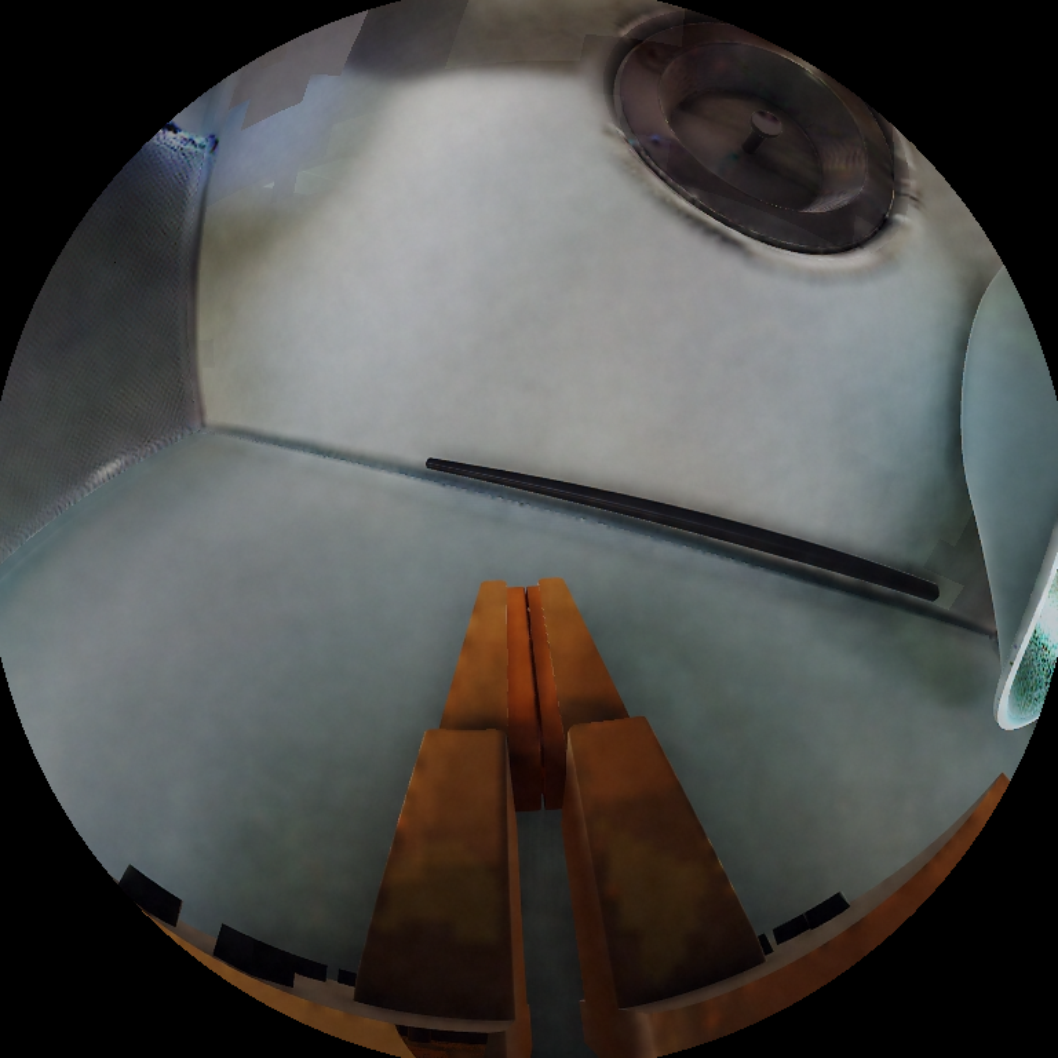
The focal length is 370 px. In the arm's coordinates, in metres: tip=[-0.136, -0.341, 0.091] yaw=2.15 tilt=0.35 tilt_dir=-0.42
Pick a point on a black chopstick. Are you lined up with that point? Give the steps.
Black chopstick: pixel (711, 525)
Spot straight below the gripper: (577, 467)
Offset right in the picture ≈ 0.048 m
Offset up in the picture ≈ -0.013 m
Picture right, in the arm's axes = (cos(yaw), sin(yaw)) = (cos(2.15), sin(2.15)) = (-0.547, 0.837)
Picture up, in the arm's axes = (-sin(yaw), cos(yaw)) = (-0.837, -0.547)
Move = offset right * picture right + offset up * picture up = 0.048 * (-0.547, 0.837) + (-0.013) * (-0.837, -0.547) = (-0.015, 0.047) m
Target = tip + move = (-0.136, -0.341) + (-0.015, 0.047) = (-0.151, -0.294) m
Distance to move = sqrt((-0.015)^2 + 0.047^2) = 0.049 m
Lined up (within 0.02 m)? 0.049 >= 0.02, so no
